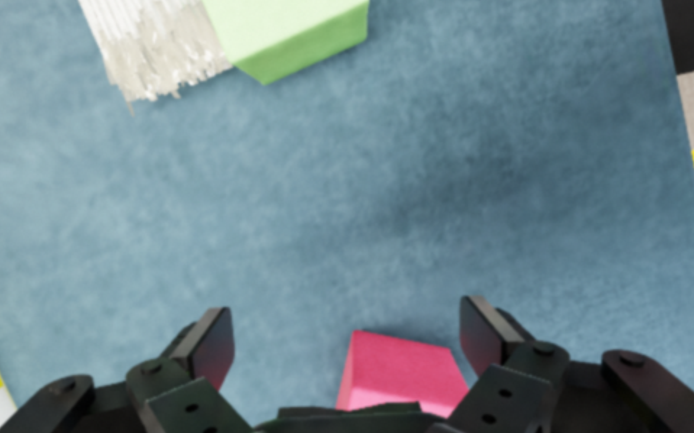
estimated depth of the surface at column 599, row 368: 4 inches
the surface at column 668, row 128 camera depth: 10 inches
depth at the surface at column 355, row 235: 10 inches
